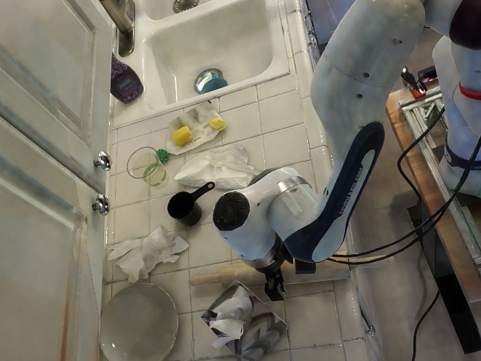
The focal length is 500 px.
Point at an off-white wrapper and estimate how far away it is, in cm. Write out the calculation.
Location: (198, 118)
Opposite edges: (166, 143), (218, 115)
Size in the image = sqrt((218 - 166)**2 + (143 - 115)**2) = 59 px
Physical size ~ 16.7 cm
Distance = focal length * physical size / size in the image = 500 * 16.7 / 59 = 141.5 cm
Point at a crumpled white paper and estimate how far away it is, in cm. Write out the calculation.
Location: (142, 264)
Opposite edges: (120, 267), (180, 237)
Size in the image = sqrt((180 - 120)**2 + (267 - 237)**2) = 67 px
Physical size ~ 17.4 cm
Distance = focal length * physical size / size in the image = 500 * 17.4 / 67 = 129.9 cm
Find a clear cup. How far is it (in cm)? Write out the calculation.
Location: (140, 169)
Opposite edges: (137, 150), (155, 189)
Size in the image = sqrt((155 - 137)**2 + (189 - 150)**2) = 43 px
Physical size ~ 12.1 cm
Distance = focal length * physical size / size in the image = 500 * 12.1 / 43 = 140.7 cm
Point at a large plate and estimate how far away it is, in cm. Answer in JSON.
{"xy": [150, 316], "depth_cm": 123.4}
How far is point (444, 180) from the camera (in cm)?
120.7
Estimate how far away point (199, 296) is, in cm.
121.0
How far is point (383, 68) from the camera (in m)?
0.66
